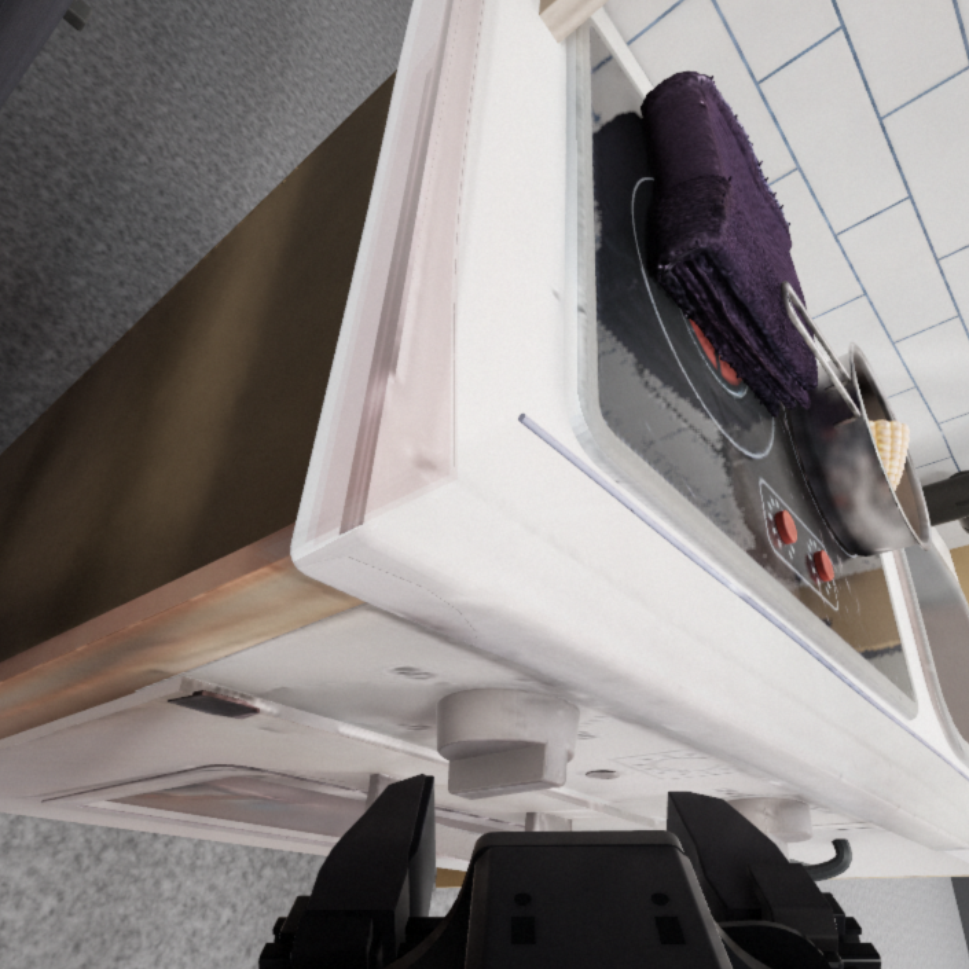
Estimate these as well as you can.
Left of the end effector or right of it, where's the knob at pixel 484,738? -> left
Describe the move, relative to the hand, that would put the fingertips at the purple napkin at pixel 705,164. -> 55 millimetres to the right; 178 millimetres up; 105 millimetres forward
how far from the silver metal pot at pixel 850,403 are the gripper tips right now -> 206 millimetres
How far should the end effector advance along its axis to be level with the knob at pixel 484,738? -> 27 millimetres
How far do the fingertips need to slide left or right to match up with point 583,238? -> 10 millimetres to the right
Need the vertical delta between the gripper's pointing axis and the knob at pixel 484,738 in tool coordinates. -> 10 millimetres up
